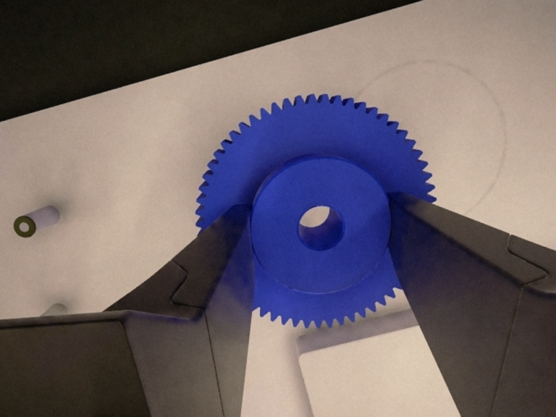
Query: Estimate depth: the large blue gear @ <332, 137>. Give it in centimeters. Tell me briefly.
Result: The large blue gear @ <332, 137> sits about 10.8 cm away.
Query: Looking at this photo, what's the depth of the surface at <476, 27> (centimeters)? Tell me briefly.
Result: Estimated at 15.5 cm.
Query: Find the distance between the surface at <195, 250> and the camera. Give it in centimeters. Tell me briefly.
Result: About 7.9 cm from the camera.
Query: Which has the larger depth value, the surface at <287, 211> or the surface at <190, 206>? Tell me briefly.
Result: It would be the surface at <190, 206>.
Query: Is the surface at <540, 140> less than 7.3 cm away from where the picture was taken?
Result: no
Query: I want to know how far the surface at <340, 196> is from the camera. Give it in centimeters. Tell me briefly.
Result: Roughly 10.1 cm.
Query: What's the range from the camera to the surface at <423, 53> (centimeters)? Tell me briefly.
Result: Around 15.6 cm.
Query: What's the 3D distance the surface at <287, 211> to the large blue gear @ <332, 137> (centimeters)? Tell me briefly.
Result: Straight line: 2.3 cm.
